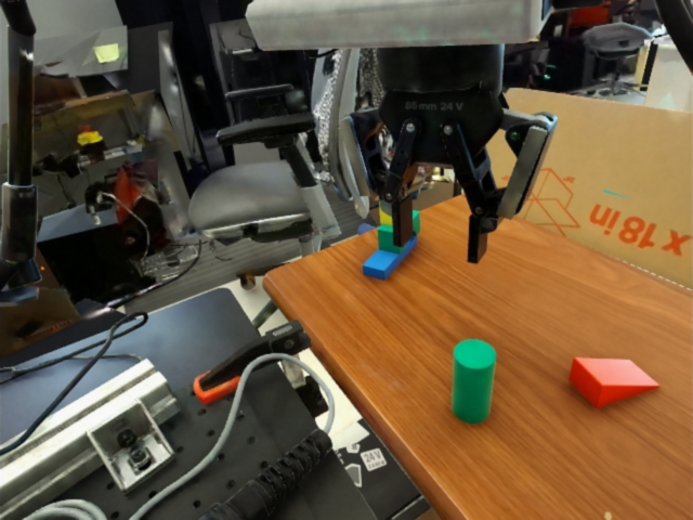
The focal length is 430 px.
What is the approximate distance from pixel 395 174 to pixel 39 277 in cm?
40.9

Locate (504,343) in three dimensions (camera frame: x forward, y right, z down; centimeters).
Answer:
(40.0, 14.5, 7.7)

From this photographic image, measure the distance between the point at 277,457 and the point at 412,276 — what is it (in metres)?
0.26

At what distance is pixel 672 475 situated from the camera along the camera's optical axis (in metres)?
0.28

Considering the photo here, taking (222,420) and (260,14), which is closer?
(260,14)

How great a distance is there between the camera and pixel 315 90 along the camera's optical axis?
155.5 centimetres

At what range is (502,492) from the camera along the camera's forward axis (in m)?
0.29

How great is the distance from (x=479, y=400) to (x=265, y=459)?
0.16 metres

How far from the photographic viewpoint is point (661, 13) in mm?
100

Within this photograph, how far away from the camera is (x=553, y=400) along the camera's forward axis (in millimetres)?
344

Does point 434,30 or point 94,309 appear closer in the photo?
point 434,30

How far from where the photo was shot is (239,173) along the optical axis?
1587 mm

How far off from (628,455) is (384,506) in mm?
833

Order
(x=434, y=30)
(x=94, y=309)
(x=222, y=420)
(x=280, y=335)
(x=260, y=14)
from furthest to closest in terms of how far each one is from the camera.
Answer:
(x=94, y=309)
(x=280, y=335)
(x=222, y=420)
(x=260, y=14)
(x=434, y=30)

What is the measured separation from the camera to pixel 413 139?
284mm

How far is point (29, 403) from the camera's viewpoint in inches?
16.25

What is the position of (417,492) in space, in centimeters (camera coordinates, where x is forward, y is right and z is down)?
(102.1, 16.7, 54.7)

